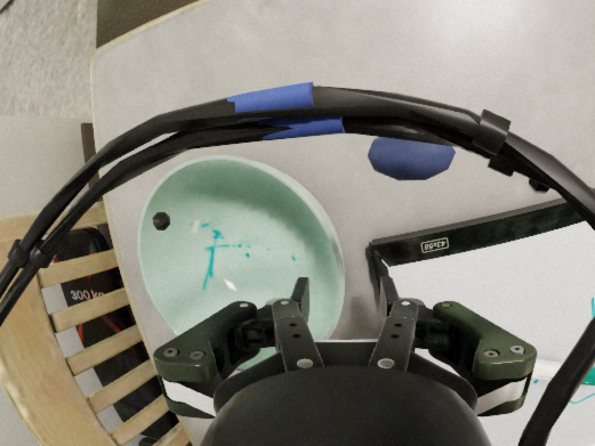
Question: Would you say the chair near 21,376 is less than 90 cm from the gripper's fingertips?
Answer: yes

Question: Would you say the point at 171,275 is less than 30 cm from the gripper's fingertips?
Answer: yes

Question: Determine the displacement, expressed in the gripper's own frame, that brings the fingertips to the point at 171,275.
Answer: 13.5 cm to the left, 1.0 cm down and 3.9 cm forward

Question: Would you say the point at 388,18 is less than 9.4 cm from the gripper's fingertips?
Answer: no

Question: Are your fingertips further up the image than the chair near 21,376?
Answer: yes

